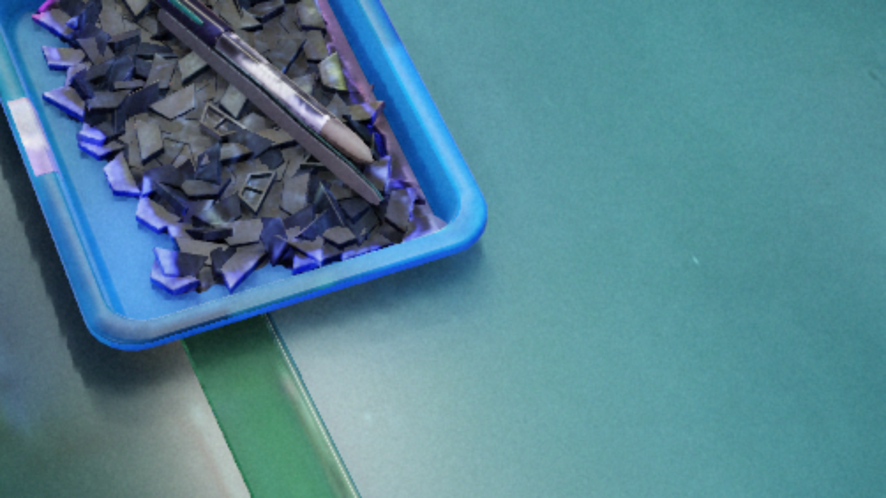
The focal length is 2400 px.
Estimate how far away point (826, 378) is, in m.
1.00
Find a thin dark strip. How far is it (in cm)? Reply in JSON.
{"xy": [205, 50], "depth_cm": 109.4}
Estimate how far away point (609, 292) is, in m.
1.03
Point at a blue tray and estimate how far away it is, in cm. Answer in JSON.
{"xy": [2, 0], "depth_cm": 111.8}
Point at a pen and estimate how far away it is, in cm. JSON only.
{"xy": [325, 128], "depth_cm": 106.1}
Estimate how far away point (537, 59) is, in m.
1.11
